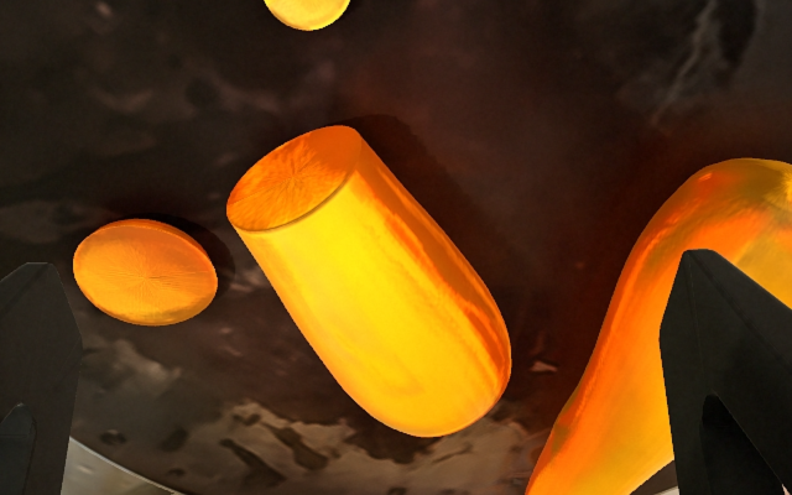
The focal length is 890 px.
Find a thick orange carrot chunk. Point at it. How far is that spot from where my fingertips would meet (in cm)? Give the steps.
Where the fingertips would meet: pixel (365, 297), depth ≈ 9.8 cm
Thick orange carrot chunk: pixel (381, 277), depth ≈ 24.1 cm
Ahead = object depth − fingertip depth = 24.1 − 9.8 = 14.3 cm
Right of the fingertips ≈ -0.1 cm
Down from the fingertips ≈ 0.3 cm
Total distance = √(ahead² + right² + down²) = √(14.3² + (-0.1)² + 0.3²) = 14.3 cm
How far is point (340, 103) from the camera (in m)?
0.257
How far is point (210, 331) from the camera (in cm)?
31.9
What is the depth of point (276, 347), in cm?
32.5
